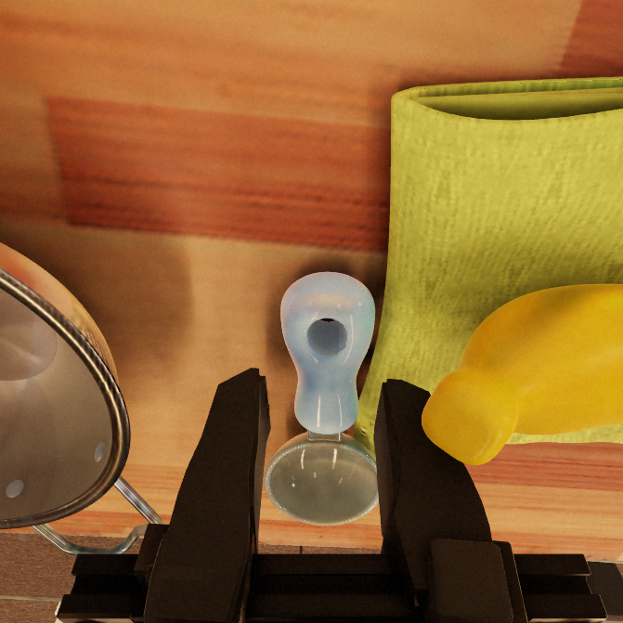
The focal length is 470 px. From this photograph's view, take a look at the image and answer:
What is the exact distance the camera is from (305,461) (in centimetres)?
15.6

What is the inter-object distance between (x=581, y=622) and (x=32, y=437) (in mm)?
144

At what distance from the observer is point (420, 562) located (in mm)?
85

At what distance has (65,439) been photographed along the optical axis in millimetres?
139

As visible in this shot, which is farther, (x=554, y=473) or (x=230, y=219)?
(x=554, y=473)

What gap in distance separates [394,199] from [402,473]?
0.187ft

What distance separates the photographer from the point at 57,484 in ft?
0.438

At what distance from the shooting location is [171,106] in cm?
9.7

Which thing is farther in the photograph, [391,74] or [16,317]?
[16,317]

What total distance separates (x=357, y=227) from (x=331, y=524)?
0.310 feet

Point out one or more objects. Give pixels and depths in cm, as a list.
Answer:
- yellow banana (551, 360): 8.3 cm
- scoop (335, 353): 11.1 cm

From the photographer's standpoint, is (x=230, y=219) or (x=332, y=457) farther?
(x=332, y=457)

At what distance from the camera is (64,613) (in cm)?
8.5

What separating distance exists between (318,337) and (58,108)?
75mm

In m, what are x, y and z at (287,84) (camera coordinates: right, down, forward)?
(-0.005, -0.046, 0.094)

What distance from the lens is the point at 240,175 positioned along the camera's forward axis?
0.105 meters

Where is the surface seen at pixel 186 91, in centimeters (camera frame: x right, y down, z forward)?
(-2.6, -4.5, 9.5)

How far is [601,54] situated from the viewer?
0.091 meters
